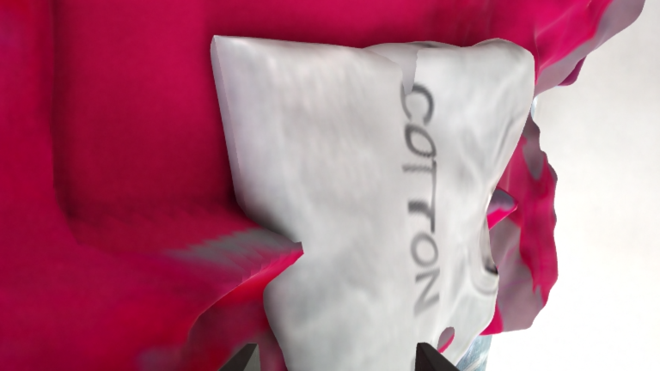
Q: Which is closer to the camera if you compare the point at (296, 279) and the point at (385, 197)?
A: The point at (296, 279).
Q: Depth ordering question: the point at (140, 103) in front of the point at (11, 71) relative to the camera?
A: Nope.
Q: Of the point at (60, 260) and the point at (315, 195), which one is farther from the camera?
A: The point at (315, 195).
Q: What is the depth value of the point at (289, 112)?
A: 131 mm.
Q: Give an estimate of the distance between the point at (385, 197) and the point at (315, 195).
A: 41 mm.
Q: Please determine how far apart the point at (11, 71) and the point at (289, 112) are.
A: 71 mm.
